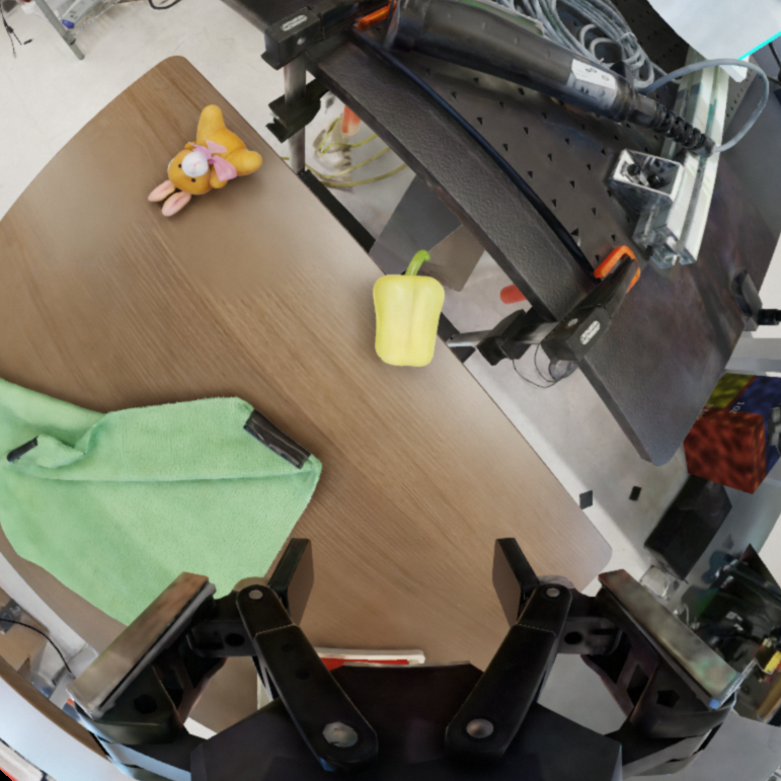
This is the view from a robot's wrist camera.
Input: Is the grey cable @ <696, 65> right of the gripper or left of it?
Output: right
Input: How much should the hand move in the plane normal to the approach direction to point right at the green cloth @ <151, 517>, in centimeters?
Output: left 19.0 centimeters / down 4.8 centimeters
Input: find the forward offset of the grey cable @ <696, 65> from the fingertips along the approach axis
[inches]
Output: 1.0 inches
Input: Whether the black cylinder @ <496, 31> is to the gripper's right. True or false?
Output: true
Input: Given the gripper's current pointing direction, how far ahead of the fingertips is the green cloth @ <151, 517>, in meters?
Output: 0.095 meters
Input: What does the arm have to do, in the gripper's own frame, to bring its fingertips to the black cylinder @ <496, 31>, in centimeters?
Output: right 5.9 centimeters / up 27.8 centimeters / forward 4.7 centimeters
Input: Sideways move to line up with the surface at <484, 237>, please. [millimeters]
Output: right 56 millimeters
